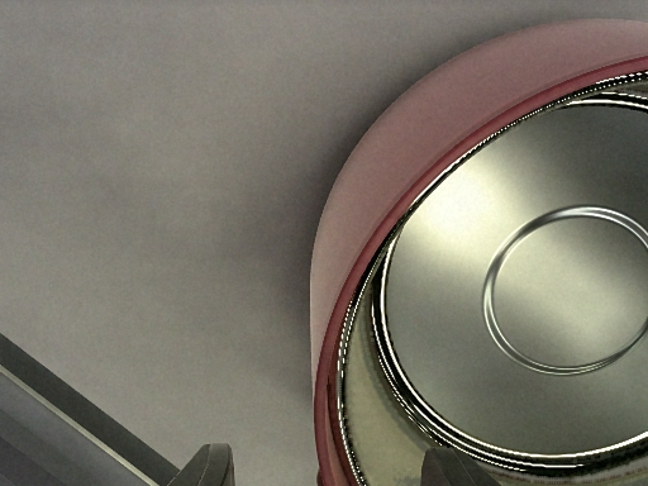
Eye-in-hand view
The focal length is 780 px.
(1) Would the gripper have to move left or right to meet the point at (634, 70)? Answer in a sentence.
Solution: Compared with the jaws, the point at (634, 70) is off to the right.
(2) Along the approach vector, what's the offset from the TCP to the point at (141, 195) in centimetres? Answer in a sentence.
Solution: Depth-wise, along the approach, the point at (141, 195) lies in front of the fingers by 9 centimeters.
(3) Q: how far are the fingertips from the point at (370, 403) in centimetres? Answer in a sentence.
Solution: The gap from the gripper tips to the point at (370, 403) is around 9 centimeters.
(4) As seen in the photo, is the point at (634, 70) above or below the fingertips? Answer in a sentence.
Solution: In the photo, the point at (634, 70) is above the fingertips.
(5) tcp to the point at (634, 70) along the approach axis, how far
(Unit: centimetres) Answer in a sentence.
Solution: The along-axis distance from the fingertips to the point at (634, 70) works out to 5 centimeters.
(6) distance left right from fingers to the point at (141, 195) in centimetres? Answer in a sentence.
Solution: The lateral move that lines the hand up with the point at (141, 195) is 5 centimeters left.
